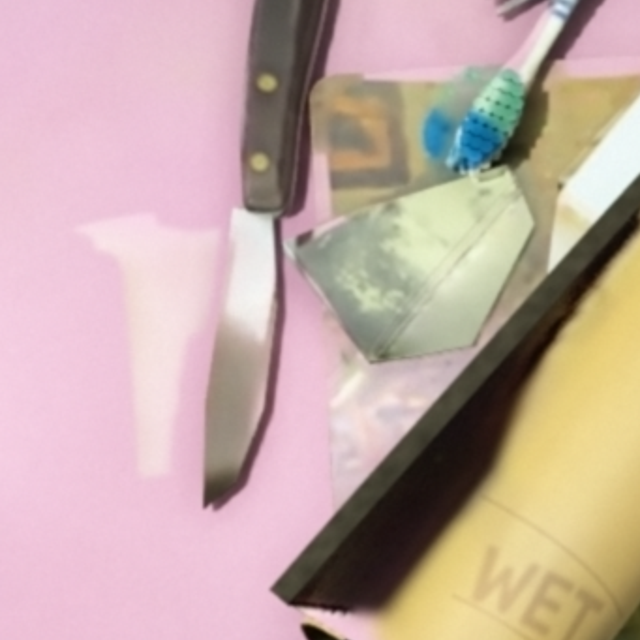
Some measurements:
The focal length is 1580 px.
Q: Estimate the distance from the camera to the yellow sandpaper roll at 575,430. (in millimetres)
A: Approximately 332 mm.
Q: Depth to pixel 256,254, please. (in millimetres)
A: Approximately 415 mm.
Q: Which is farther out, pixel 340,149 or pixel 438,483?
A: Pixel 340,149.
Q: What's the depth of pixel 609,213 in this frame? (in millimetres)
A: Approximately 370 mm.
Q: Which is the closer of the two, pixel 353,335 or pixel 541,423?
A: Pixel 541,423.
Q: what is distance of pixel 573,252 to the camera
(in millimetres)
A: Approximately 367 mm.
